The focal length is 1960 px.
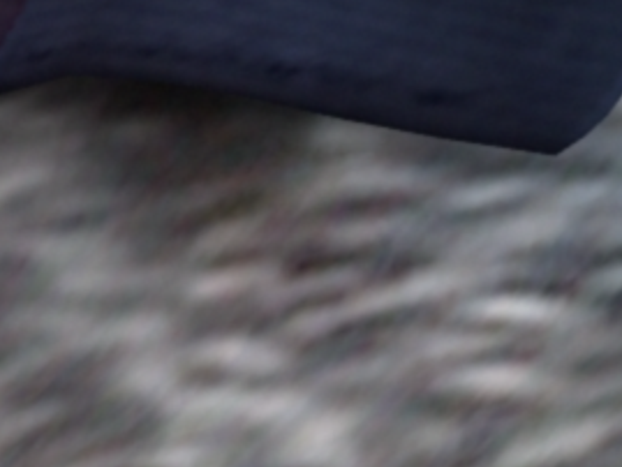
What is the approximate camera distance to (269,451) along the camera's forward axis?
0.881 ft

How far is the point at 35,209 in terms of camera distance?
0.957 ft

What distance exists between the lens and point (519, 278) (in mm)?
281

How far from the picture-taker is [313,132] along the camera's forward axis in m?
0.289

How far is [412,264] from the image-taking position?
282 mm

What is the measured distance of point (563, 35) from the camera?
11.03 inches

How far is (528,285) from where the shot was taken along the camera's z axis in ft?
0.920

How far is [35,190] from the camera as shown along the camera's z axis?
29.3cm

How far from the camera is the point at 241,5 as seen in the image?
28.6cm

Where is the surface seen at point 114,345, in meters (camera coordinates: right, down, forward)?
(-0.028, 0.016, 0.280)

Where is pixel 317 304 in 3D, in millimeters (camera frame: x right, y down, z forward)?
(1, 10, 280)

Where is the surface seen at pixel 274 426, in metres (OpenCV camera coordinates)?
(-0.005, 0.027, 0.271)
